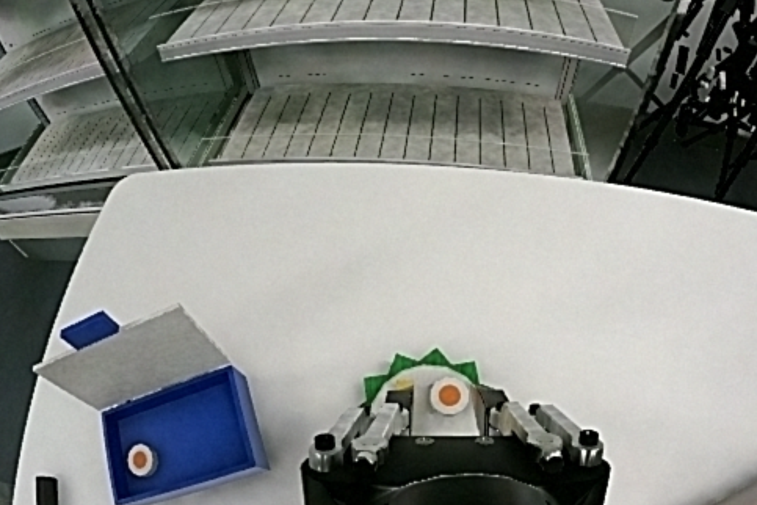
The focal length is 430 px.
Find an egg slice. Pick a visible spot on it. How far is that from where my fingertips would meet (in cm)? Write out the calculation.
Where the fingertips would meet: at (442, 389), depth ≈ 23.5 cm
Egg slice: at (453, 389), depth ≈ 26.9 cm
Forward = object depth − fingertip depth = 26.9 − 23.5 = 3.4 cm
Right of the fingertips ≈ 1.0 cm
Down from the fingertips ≈ 0.6 cm
Total distance = √(forward² + right² + down²) = √(3.4² + 1.0² + 0.6²) = 3.6 cm
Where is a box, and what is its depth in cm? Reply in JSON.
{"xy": [209, 454], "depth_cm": 28.4}
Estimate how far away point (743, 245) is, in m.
0.36
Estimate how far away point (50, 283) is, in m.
1.22
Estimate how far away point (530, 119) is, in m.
1.03
